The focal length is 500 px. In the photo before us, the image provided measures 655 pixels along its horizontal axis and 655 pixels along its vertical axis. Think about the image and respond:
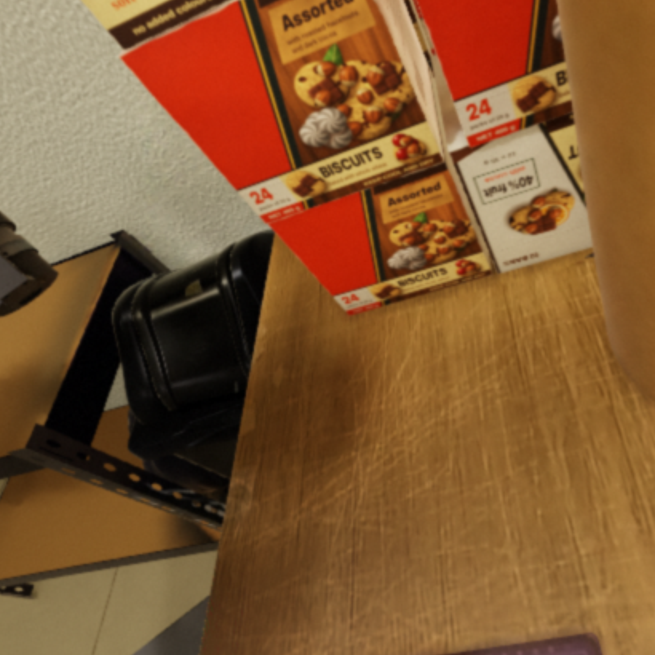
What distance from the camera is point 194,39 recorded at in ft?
1.00

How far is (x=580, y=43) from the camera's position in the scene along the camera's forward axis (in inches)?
6.90

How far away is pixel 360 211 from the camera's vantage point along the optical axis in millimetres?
421

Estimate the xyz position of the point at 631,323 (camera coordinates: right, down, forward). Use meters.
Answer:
(0.199, -0.005, 0.296)

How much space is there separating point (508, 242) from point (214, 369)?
47.7cm

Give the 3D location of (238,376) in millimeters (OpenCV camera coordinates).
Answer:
(-114, 58, 755)

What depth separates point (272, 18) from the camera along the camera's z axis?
0.29 meters

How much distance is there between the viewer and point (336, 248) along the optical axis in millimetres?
462

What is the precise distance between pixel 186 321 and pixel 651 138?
697mm

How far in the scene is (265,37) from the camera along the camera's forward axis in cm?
30.0

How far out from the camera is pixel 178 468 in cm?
109.2

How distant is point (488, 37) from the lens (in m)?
0.28

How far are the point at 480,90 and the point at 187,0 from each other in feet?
0.62

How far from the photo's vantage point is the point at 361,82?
1.044ft

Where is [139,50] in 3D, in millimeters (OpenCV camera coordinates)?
(-113, -176, 315)
